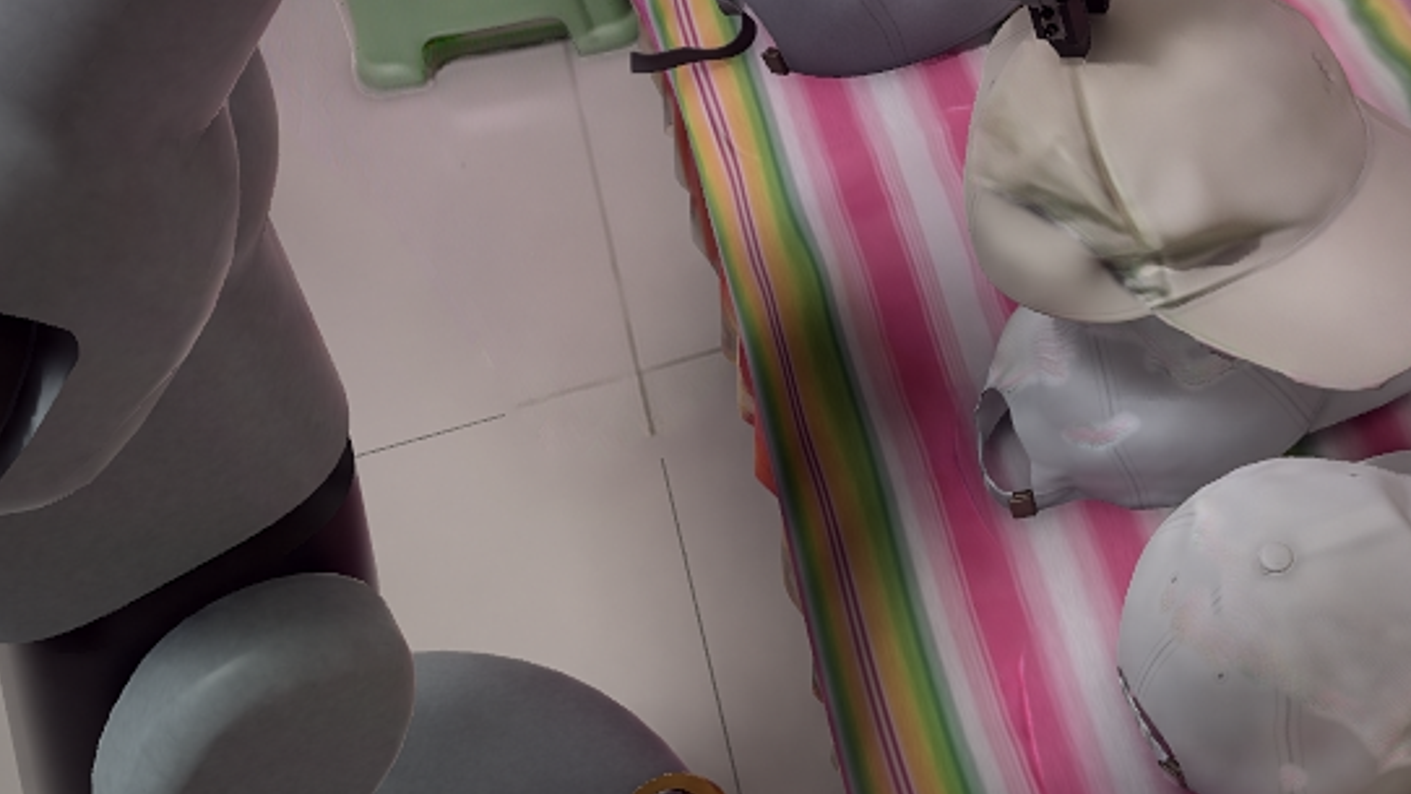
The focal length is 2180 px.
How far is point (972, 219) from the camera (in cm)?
102.1
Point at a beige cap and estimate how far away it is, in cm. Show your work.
Position in the image: (1105, 196)
Edge pixels: (1201, 345), (1293, 5)
Size in the image = √((1293 − 1201)² + (345 − 5)²) = 352 px
Actual size ≈ 16.5 cm
Depth = focal length × actual size ÷ size in the image = 2180 × 16.5 ÷ 352 = 102.2 cm
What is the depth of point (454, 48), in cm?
225.1
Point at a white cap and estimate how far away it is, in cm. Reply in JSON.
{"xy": [1279, 717], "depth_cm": 97.5}
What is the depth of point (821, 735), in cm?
168.8
